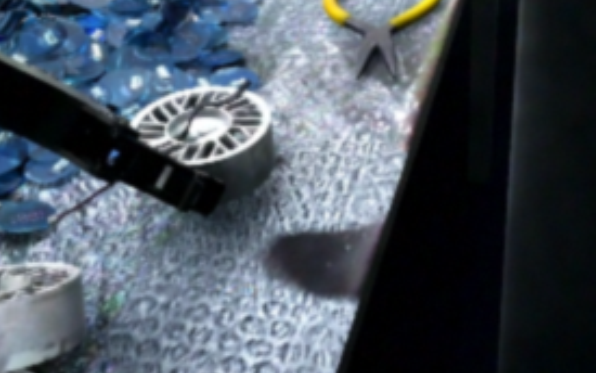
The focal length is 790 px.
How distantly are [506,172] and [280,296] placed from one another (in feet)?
4.470

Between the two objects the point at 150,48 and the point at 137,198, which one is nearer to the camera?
the point at 137,198

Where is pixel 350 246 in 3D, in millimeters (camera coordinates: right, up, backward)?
(24, -28, -384)

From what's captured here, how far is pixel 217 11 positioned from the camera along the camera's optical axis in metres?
0.602

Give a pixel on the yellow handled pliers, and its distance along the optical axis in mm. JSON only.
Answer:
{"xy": [369, 33], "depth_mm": 544}

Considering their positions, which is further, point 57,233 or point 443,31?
point 443,31

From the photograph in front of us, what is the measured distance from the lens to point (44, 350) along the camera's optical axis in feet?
0.980

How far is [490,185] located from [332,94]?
1.178 meters

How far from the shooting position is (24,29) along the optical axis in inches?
21.03

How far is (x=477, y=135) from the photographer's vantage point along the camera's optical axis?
1.565 metres

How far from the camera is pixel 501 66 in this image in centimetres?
200.2

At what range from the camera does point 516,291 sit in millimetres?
236

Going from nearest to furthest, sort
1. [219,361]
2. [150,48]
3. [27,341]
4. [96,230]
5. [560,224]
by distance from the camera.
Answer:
[560,224] → [27,341] → [219,361] → [96,230] → [150,48]

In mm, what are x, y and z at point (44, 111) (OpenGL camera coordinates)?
(-104, 31, -316)

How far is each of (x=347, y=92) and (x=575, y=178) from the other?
0.321m

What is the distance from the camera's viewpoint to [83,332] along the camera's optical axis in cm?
32.2

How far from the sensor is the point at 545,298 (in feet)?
0.711

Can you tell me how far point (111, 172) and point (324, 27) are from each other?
296mm
